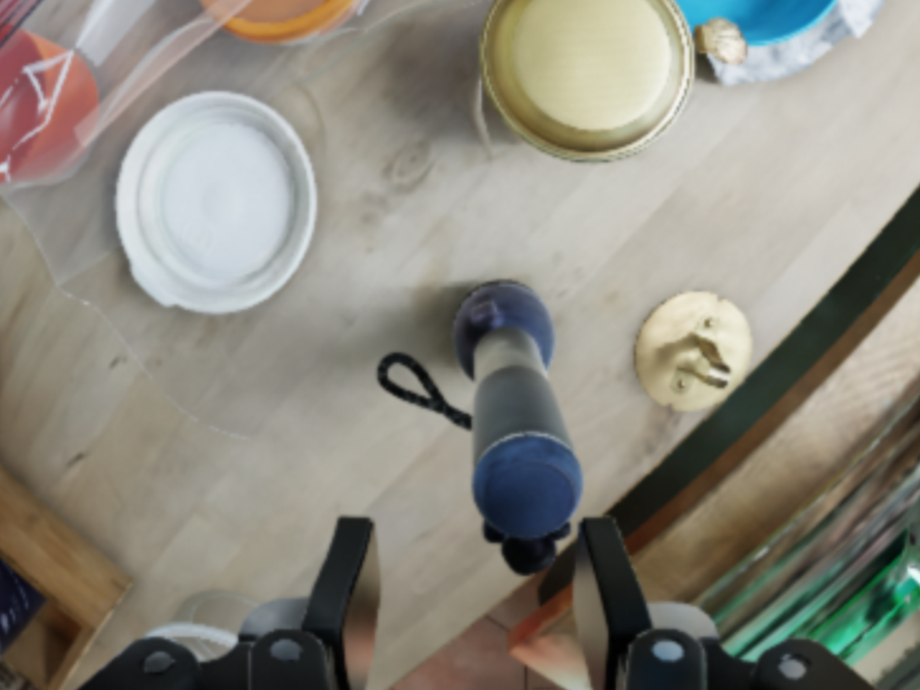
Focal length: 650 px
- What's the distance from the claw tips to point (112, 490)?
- I'd put it at 281 mm.
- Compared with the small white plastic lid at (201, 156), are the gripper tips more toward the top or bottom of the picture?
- The gripper tips are closer to the bottom edge than the small white plastic lid at (201, 156).
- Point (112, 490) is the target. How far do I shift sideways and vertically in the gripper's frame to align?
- The sideways and vertical offset from the gripper's axis to point (112, 490) is 205 mm left and 94 mm down.
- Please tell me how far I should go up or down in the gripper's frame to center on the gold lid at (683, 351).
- The TCP, moving up or down in the gripper's own frame to center on the gold lid at (683, 351), needs to go 10 mm down.
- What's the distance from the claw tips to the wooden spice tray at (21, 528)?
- I'd put it at 313 mm.
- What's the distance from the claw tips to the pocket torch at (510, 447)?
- I'd put it at 25 mm.
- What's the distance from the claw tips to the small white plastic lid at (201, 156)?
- I'd put it at 223 mm.
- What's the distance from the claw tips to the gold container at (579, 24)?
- I'd put it at 162 mm.
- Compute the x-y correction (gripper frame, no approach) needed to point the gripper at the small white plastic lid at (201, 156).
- The alignment correction needed for the small white plastic lid at (201, 156) in the end effector's frame is 125 mm left and 82 mm up.
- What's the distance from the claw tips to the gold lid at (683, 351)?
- I'd put it at 191 mm.
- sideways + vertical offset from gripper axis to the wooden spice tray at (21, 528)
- It's 260 mm left and 109 mm down in the gripper's frame.
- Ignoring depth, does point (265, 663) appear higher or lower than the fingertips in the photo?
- In the photo, point (265, 663) appears lower than the fingertips.
